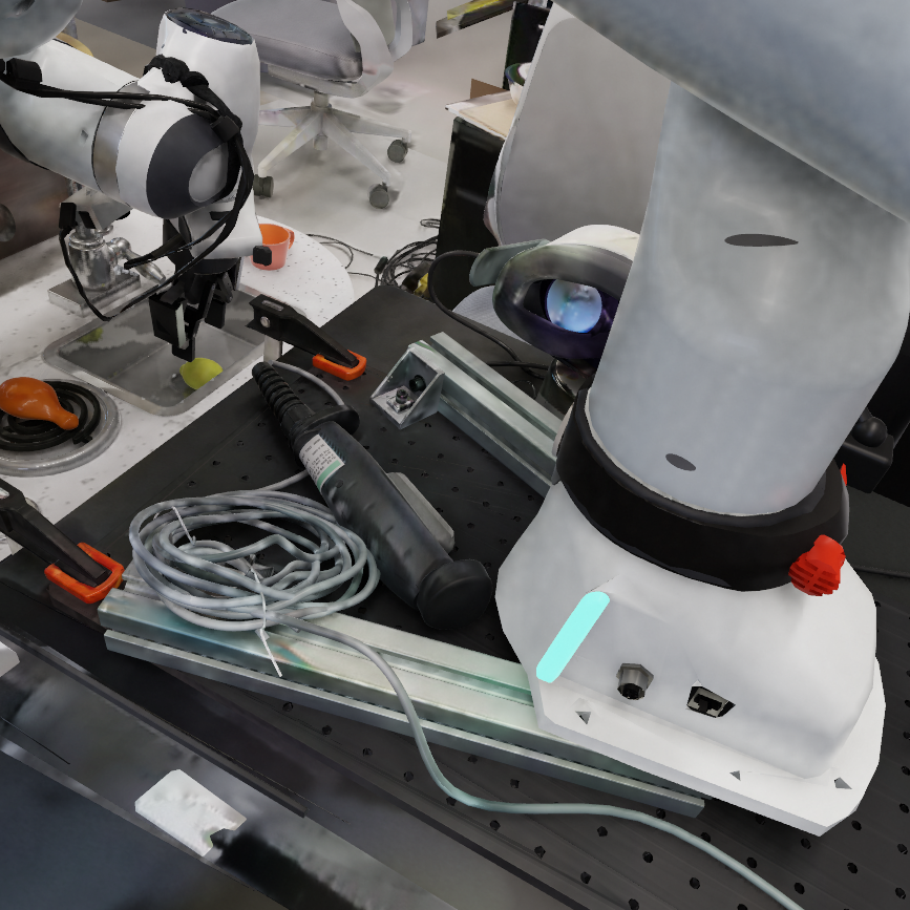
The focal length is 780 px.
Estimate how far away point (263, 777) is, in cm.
40.5
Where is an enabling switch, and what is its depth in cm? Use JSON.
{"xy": [396, 510], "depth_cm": 48.6}
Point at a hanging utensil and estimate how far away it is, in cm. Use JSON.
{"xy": [2, 226], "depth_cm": 86.7}
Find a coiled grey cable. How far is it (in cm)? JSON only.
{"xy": [245, 504], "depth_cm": 48.4}
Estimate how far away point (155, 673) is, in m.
0.437
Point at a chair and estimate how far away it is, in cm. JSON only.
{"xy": [320, 61], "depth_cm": 207.2}
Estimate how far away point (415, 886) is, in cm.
37.9
